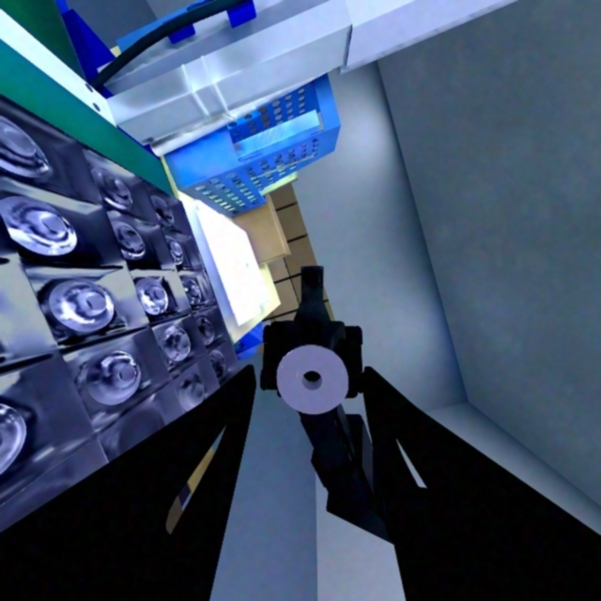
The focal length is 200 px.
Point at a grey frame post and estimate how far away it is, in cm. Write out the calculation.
Pixel: (188, 100)
Edges: (123, 130), (350, 31)
Size in the image = sqrt((350 - 123)^2 + (130 - 31)^2) = 248 px
Physical size: about 33.0 cm
Distance from the camera = focal length * physical size / size in the image = 200 * 33.0 / 248 = 26.6 cm
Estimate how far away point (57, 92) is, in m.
0.21
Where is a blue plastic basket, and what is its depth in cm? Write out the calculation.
Pixel: (211, 155)
Edges: (185, 193), (338, 116)
Size in the image = sqrt((338 - 185)^2 + (193 - 116)^2) = 171 px
Physical size: about 31.5 cm
Distance from the camera = focal length * physical size / size in the image = 200 * 31.5 / 171 = 36.8 cm
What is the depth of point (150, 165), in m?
0.33
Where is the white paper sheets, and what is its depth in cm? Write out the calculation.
Pixel: (234, 269)
Edges: (210, 209), (250, 319)
Size in the image = sqrt((250 - 210)^2 + (319 - 209)^2) = 117 px
Physical size: about 23.3 cm
Distance from the camera = focal length * physical size / size in the image = 200 * 23.3 / 117 = 39.8 cm
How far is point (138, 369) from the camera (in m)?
0.17
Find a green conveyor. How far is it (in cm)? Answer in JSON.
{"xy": [52, 34], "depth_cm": 23.2}
